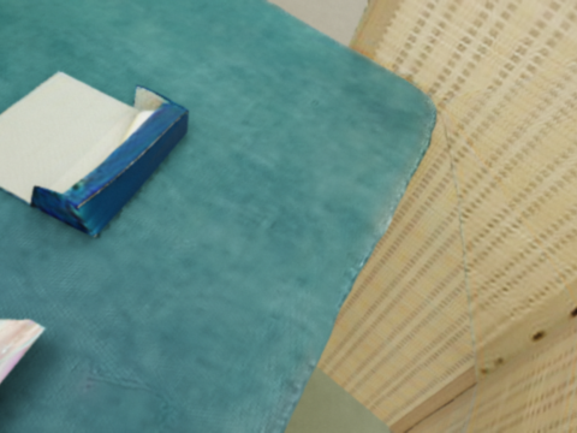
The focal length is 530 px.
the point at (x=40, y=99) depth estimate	51.5cm
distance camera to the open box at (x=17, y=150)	46.7cm
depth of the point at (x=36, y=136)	48.4cm
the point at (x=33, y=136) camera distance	48.3cm
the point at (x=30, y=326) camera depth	33.8cm
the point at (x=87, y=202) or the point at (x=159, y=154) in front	The point at (x=87, y=202)
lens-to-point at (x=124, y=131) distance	52.3cm
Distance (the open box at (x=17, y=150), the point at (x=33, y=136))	2.3cm
